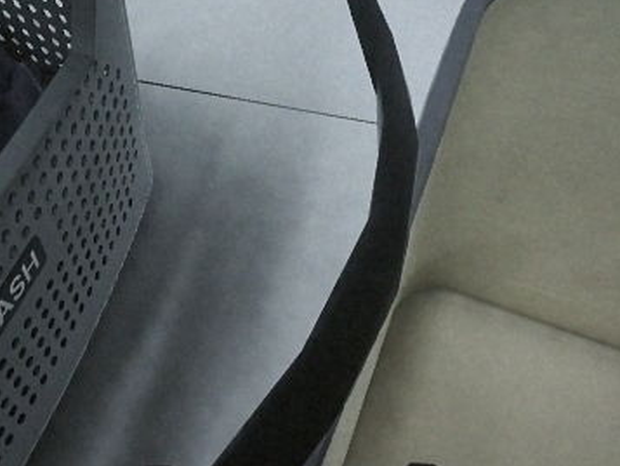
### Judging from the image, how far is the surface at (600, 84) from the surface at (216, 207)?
24.4 centimeters

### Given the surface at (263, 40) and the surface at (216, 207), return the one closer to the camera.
the surface at (216, 207)

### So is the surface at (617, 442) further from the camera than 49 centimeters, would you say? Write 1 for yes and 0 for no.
0

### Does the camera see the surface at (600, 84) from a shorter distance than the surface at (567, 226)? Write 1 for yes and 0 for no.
1

